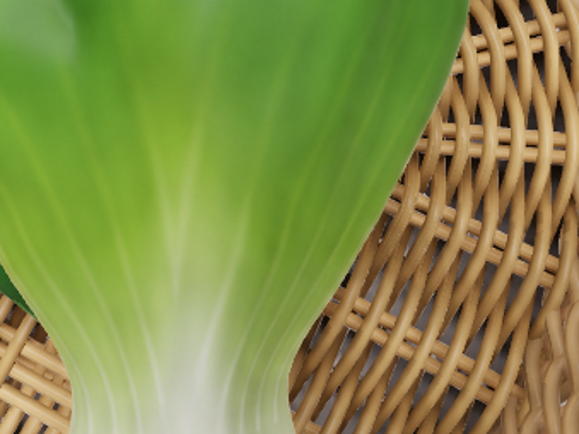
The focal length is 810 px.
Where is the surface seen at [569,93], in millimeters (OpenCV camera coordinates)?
(59, -27, 185)

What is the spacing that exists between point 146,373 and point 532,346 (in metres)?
0.09

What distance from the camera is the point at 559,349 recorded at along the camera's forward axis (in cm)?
17.9

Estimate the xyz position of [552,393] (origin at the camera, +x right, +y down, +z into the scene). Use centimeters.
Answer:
(5.3, 3.6, 17.6)

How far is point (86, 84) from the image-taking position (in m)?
0.11

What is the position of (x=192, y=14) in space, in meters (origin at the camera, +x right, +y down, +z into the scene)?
(-0.013, -0.028, 0.109)

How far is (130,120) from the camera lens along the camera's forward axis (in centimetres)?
11.4

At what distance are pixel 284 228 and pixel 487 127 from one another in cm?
7.4

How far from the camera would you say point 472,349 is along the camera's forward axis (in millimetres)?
190

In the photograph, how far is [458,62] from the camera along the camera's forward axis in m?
0.18

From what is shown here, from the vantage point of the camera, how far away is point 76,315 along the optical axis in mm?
124

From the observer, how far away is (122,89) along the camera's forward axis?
113mm

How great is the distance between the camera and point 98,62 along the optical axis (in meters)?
0.11

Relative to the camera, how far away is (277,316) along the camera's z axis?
0.13m
